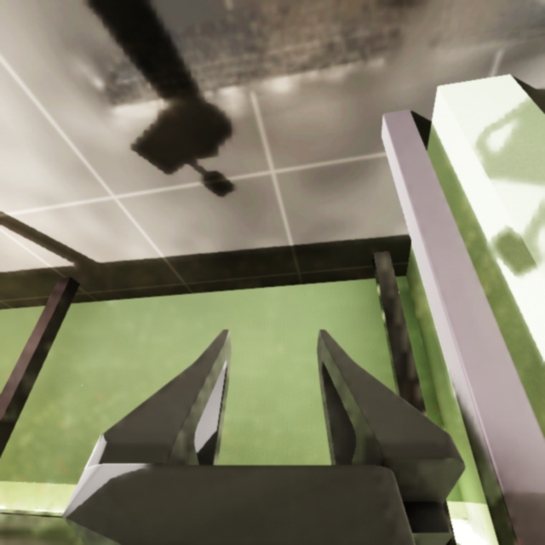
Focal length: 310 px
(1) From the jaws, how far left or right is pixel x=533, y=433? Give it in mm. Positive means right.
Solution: 240
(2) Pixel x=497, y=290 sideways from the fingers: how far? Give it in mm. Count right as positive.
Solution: 316
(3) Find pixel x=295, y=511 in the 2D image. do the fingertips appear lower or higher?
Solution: higher
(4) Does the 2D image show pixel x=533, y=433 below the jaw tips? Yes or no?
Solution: yes
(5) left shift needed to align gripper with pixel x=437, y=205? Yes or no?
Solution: no
